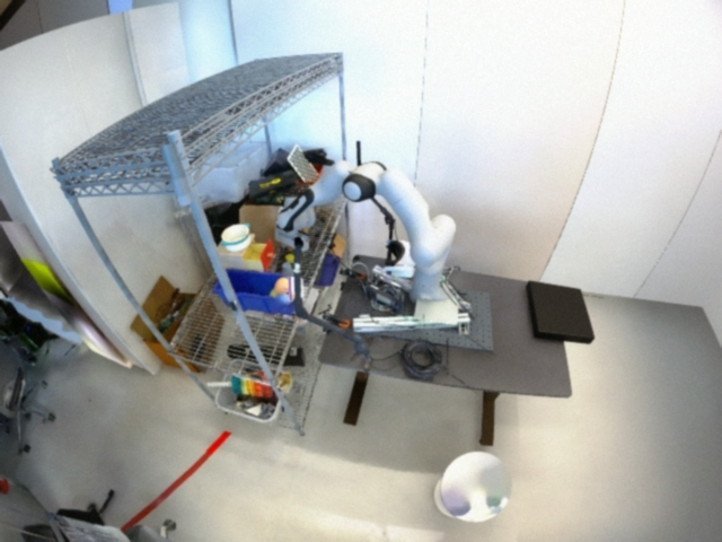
(1) Is the black flat box at (560, 316) more remote from the camera than the wooden box at (258, 258)?
Solution: no
(2) Which of the two, the rectangular panel at (297, 158) or the white pot at (234, 236), is further from the camera?
Solution: the rectangular panel
(3) The white container at (468, 486) is less than 8 feet from camera, true?
Solution: yes
